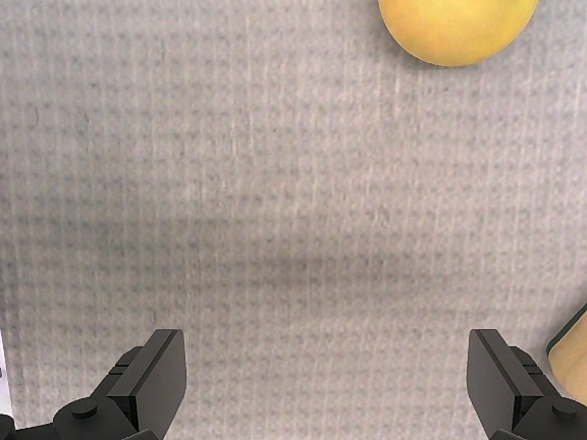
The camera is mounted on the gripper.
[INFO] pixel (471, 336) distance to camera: 0.145 metres
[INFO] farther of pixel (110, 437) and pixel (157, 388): Pixel (157, 388)
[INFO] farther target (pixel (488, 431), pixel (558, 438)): Pixel (488, 431)
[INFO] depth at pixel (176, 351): 0.147 metres
